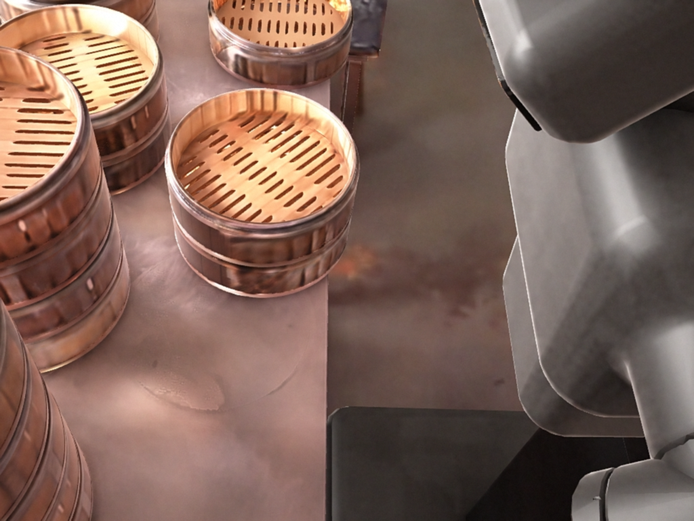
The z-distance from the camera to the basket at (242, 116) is 85.5 centimeters.
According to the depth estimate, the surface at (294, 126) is 85.5 centimeters from the camera.
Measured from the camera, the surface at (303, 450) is 72.1 centimeters away.
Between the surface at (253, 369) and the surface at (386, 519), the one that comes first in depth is the surface at (253, 369).
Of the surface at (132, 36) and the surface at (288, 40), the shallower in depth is the surface at (132, 36).
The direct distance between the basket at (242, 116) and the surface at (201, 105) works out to 6.4 centimeters.
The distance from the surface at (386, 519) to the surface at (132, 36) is 91.5 centimeters.
